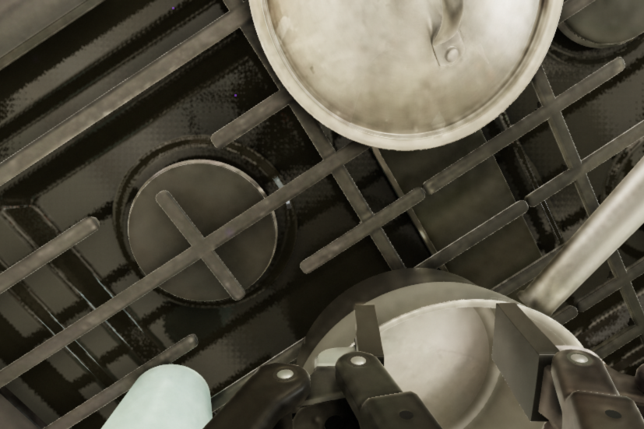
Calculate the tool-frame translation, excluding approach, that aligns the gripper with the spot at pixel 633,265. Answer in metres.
0.201 metres right and 0.044 metres down
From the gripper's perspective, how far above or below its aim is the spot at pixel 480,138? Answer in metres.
0.054 metres up
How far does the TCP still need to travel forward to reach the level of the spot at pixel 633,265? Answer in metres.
~0.209 metres
